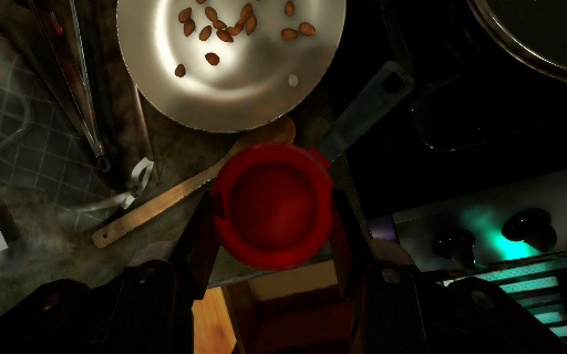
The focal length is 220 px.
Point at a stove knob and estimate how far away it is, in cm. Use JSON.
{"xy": [538, 220], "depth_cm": 22.3}
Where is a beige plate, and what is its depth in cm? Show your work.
Location: (219, 93)
Edge pixels: (126, 66), (328, 66)
Size in pixels = 328 − 126 = 202 px
Real size ≈ 23.1 cm
Depth = focal length × real size ÷ size in pixels = 220 × 23.1 ÷ 202 = 25.2 cm
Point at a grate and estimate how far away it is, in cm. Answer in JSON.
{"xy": [500, 129], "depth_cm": 18.7}
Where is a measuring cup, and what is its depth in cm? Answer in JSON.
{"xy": [276, 207], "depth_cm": 11.7}
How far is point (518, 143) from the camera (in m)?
0.223
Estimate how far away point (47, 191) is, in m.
0.283
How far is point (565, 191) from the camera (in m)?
0.224
